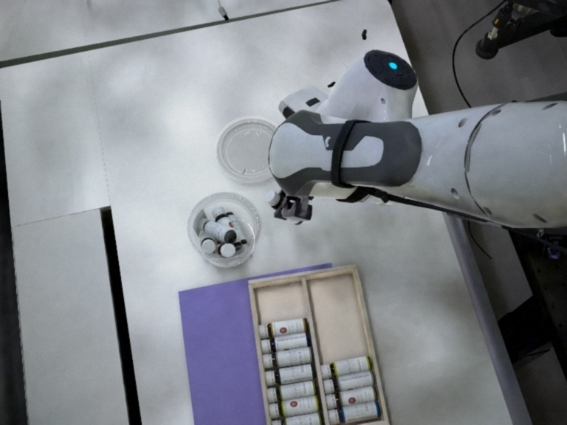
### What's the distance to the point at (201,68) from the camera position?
around 53.6 inches

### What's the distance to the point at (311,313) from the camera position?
around 46.2 inches

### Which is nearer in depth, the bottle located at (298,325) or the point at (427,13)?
the bottle located at (298,325)

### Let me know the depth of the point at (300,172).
around 30.9 inches

